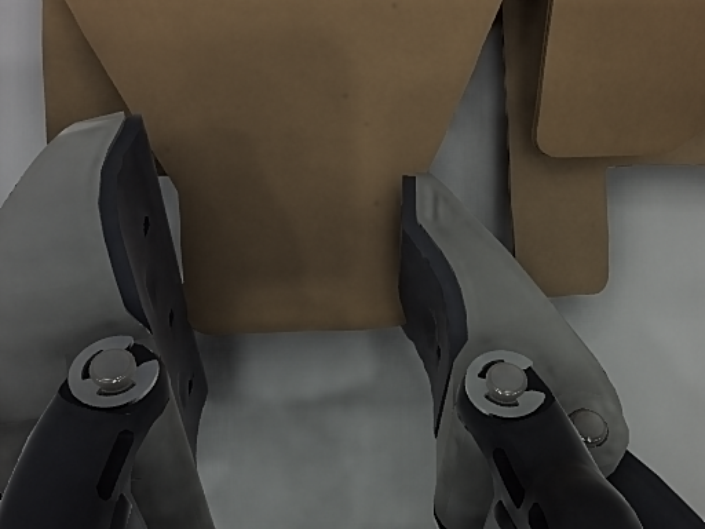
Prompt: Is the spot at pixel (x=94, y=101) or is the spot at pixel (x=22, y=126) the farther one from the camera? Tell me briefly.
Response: Farther: the spot at pixel (x=22, y=126)

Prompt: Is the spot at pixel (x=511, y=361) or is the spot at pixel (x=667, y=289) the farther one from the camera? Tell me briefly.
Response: Farther: the spot at pixel (x=667, y=289)

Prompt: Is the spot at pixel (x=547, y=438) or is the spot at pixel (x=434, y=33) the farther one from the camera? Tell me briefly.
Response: Farther: the spot at pixel (x=434, y=33)

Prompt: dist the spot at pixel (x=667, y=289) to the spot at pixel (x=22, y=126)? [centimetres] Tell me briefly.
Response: Just about 12.3 cm.

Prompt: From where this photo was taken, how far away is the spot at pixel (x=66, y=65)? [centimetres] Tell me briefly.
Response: I'd estimate 11.7 cm.

